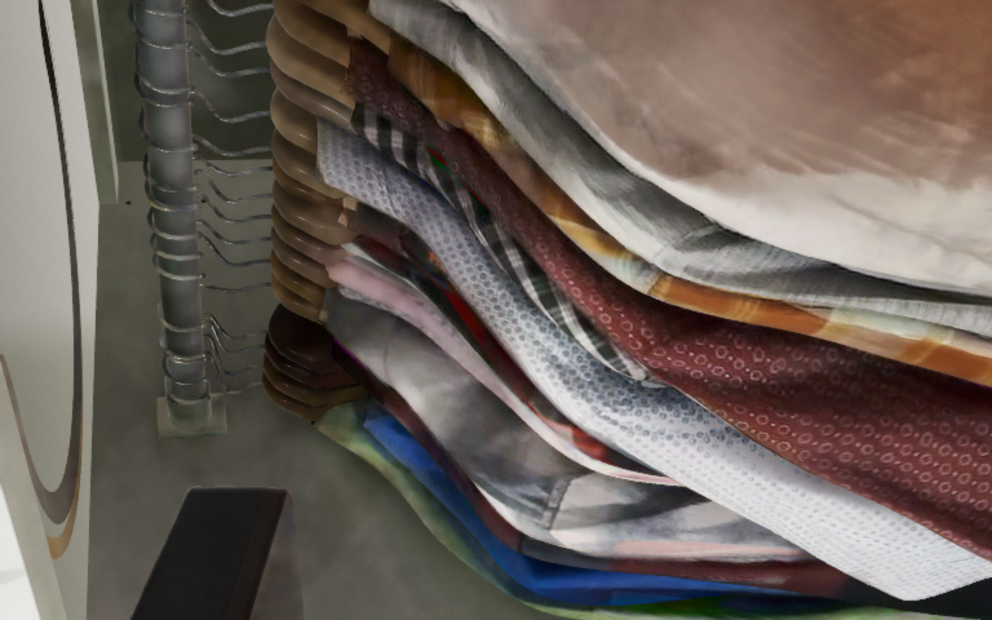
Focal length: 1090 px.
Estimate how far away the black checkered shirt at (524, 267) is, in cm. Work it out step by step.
Physical size ≈ 20.4 cm
Edges: (355, 107), (644, 381)
Apparent size = √((644 - 355)² + (381 - 107)²) = 398 px
Depth = focal length × physical size / apparent size = 1090 × 20.4 / 398 = 55.9 cm
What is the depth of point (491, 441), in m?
0.638
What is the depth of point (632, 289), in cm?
50.5
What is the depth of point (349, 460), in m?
0.805
